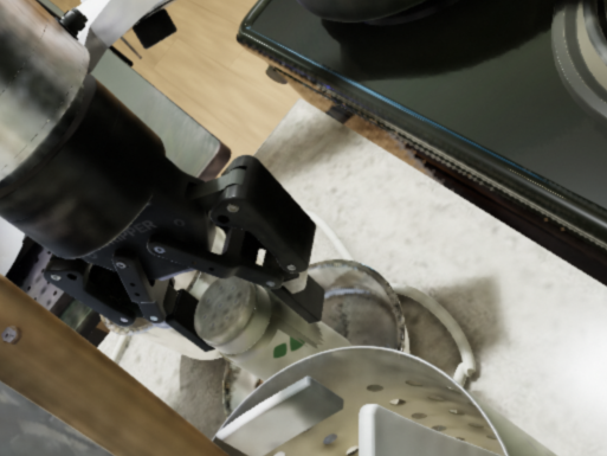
Query: Estimate the camera's range to the wooden utensil located at (152, 432).
[1] 56.5 centimetres
[2] 23.7 centimetres
[3] 36.6 centimetres
Result: 2
Query: How do point (420, 224) and point (60, 364) compare, which is closer to the camera?
[1] point (420, 224)
[2] point (60, 364)
Result: 2
Query: Depth to point (347, 134), please.
[1] 34.2 centimetres
[2] 20.1 centimetres
[3] 58.2 centimetres
[4] 11.9 centimetres
Result: 3
Query: From this vantage point, how far off is point (249, 399)?
[1] 25.6 centimetres
[2] 43.5 centimetres
Result: 1
Query: Distance of point (201, 345) from the lens?
[1] 101.5 centimetres
[2] 44.2 centimetres
[3] 67.0 centimetres
[4] 153.8 centimetres
Result: 2
